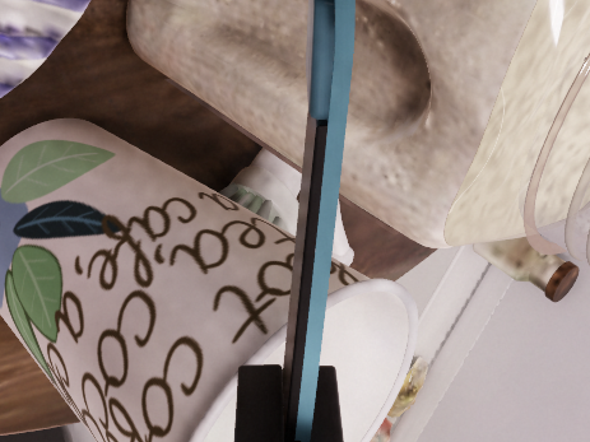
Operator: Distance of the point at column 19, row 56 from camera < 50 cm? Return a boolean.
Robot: true
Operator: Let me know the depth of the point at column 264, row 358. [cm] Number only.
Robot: 22.2
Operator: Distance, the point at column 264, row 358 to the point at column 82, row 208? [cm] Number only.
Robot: 7.3
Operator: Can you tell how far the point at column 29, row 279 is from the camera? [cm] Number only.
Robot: 26.6
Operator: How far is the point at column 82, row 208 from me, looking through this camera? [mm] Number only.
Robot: 266
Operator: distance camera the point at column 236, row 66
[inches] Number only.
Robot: 10.6
